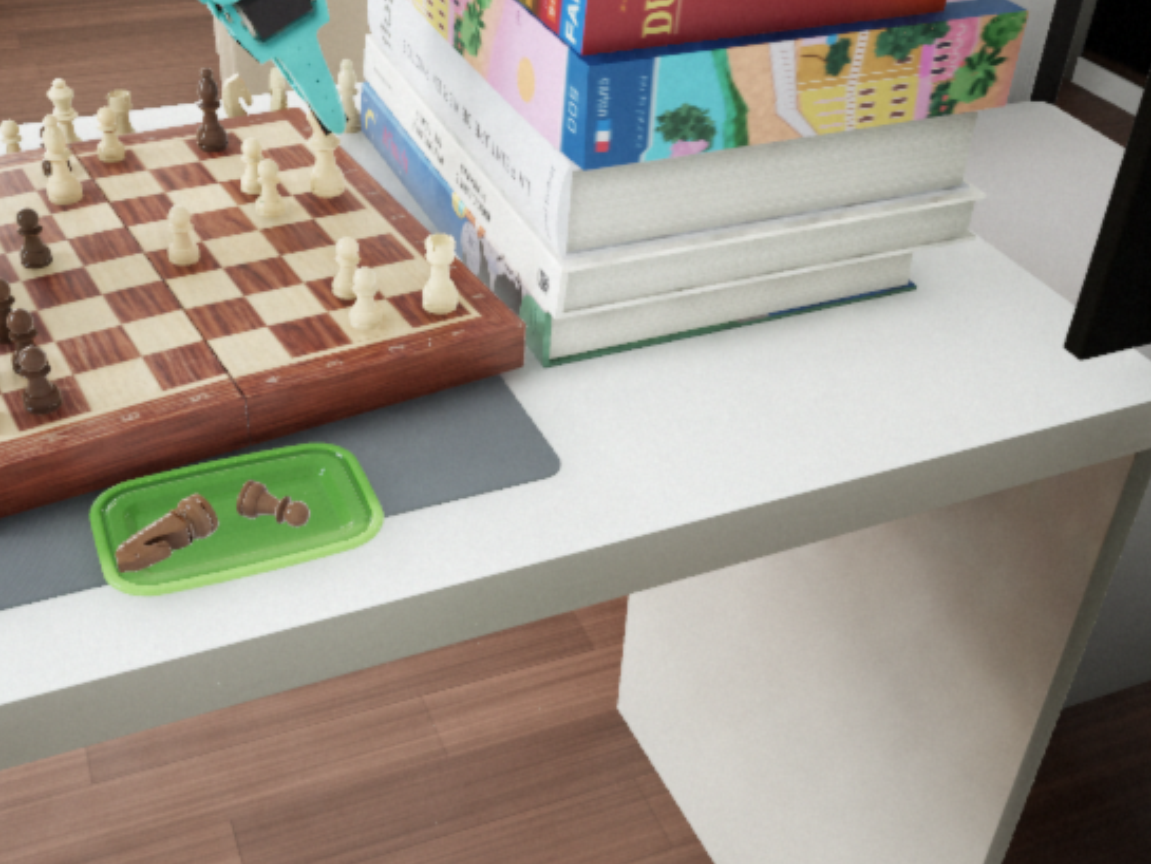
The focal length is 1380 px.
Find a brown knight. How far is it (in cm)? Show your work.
Location: (165, 537)
Endpoints: (116, 559), (213, 508)
Span in pixels = √((213 − 116)² + (559 − 508)²) = 110 px
Actual span ≈ 4.3 cm
Depth = focal length × actual span ÷ span in pixels = 1380 × 4.3 ÷ 110 = 53.9 cm
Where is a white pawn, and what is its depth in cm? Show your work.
Location: (366, 277)
Endpoints: (366, 266), (366, 329)
Span in pixels = 329 − 266 = 63 px
Actual span ≈ 3.0 cm
Depth = focal length × actual span ÷ span in pixels = 1380 × 3.0 ÷ 63 = 65.7 cm
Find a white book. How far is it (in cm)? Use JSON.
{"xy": [681, 263], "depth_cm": 67.2}
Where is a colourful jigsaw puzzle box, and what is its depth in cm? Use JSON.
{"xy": [917, 85], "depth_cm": 66.6}
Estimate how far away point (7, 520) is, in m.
0.572
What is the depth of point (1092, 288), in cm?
65.5
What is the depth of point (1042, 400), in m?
0.682
